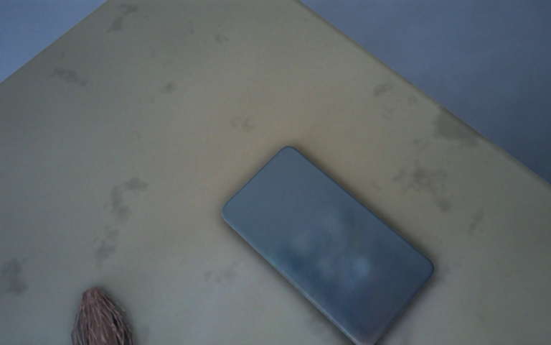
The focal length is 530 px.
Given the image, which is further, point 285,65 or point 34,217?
point 285,65

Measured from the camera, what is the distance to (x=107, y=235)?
0.44m

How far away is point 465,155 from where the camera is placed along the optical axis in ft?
1.44

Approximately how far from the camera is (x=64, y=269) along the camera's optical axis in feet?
1.41

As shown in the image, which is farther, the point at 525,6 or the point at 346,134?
the point at 525,6

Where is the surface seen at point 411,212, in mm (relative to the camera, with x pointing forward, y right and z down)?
(424, 110, 32)

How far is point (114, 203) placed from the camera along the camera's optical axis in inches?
17.61

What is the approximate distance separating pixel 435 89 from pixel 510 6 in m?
0.24

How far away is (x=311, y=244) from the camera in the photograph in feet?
1.34

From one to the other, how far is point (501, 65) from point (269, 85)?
26.32 inches

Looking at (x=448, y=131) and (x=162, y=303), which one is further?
(x=448, y=131)

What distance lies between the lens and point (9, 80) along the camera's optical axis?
0.51 meters

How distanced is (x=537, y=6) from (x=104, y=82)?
88.5 centimetres

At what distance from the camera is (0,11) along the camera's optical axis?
3.693ft

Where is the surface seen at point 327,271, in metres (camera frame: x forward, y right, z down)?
(0.400, 0.040, 0.075)

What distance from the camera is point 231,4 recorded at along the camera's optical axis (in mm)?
519

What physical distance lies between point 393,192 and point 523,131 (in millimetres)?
605
